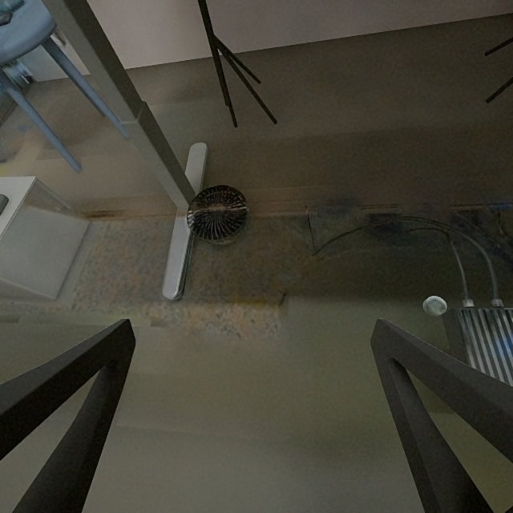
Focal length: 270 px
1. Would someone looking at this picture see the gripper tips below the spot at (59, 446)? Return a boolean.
False.
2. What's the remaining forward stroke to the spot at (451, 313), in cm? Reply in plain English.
20.5 cm.
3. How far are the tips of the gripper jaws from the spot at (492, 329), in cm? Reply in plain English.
About 39.8 cm straight-line.
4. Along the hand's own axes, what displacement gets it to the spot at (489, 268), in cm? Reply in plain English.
Move 33.7 cm to the right, 12.0 cm down and 23.5 cm forward.
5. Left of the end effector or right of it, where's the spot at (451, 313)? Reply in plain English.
Going by the photo, right.
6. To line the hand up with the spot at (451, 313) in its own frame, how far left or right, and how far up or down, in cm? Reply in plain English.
Aligning the claw with the spot at (451, 313) in gripper coordinates takes 28.4 cm to the right and 17.8 cm down.
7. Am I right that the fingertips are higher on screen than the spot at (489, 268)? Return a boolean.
False.
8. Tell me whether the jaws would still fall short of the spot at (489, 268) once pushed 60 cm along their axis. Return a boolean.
False
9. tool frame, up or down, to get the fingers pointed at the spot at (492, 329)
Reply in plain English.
Move down.
